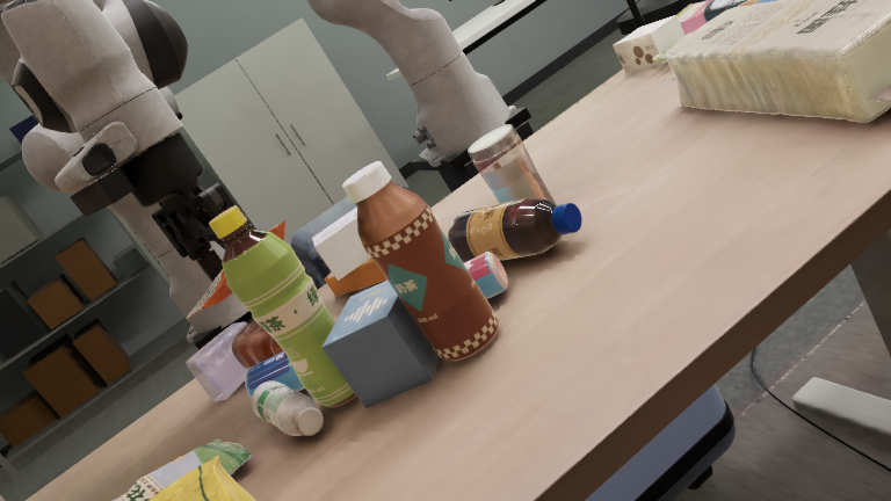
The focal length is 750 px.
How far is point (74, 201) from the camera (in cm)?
76.0
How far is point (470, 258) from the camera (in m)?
0.790
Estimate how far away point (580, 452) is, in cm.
46.0
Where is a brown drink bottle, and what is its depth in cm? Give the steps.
Position in the image: (400, 255)
Edge pixels: (373, 193), (479, 350)
Apparent size = √((479 - 373)² + (350 - 193)²) = 189 px
Actual size ≈ 16.0 cm
Depth = focal length · actual size / apparent size = 750 · 16.0 / 189 = 63.5 cm
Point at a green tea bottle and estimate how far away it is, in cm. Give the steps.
Position in the image: (263, 275)
Edge pixels: (235, 229), (347, 401)
Apparent size = √((347 - 235)² + (401 - 229)²) = 205 px
Actual size ≈ 18.6 cm
Depth = focal length · actual size / apparent size = 750 · 18.6 / 205 = 68.0 cm
